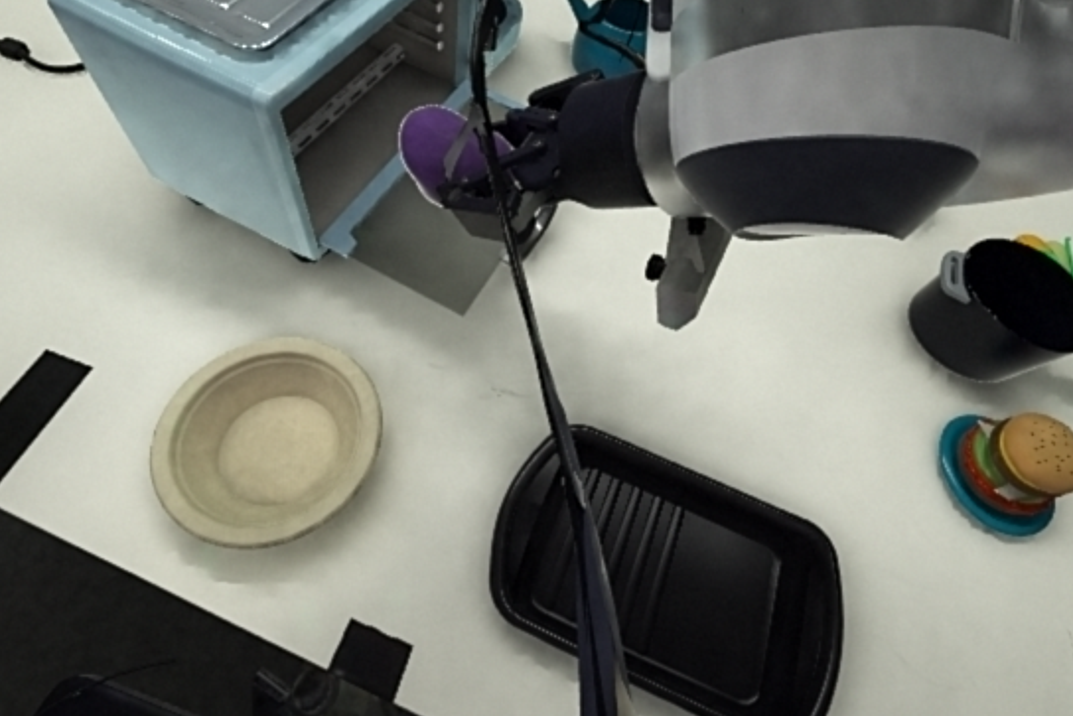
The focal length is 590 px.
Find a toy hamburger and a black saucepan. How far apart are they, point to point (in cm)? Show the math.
Toy hamburger: at (1030, 470), depth ≈ 45.8 cm
Black saucepan: at (987, 316), depth ≈ 50.4 cm
Offset across the image ≈ 11.9 cm
Depth offset = 50.4 − 45.8 = 4.6 cm
Straight-line distance = √(offset across the image² + depth offset²) = √(11.9² + 4.6²) = 12.8 cm
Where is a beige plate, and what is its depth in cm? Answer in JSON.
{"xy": [225, 442], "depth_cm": 45.8}
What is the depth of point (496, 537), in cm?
42.1
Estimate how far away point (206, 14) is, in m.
0.407
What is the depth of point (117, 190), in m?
0.565
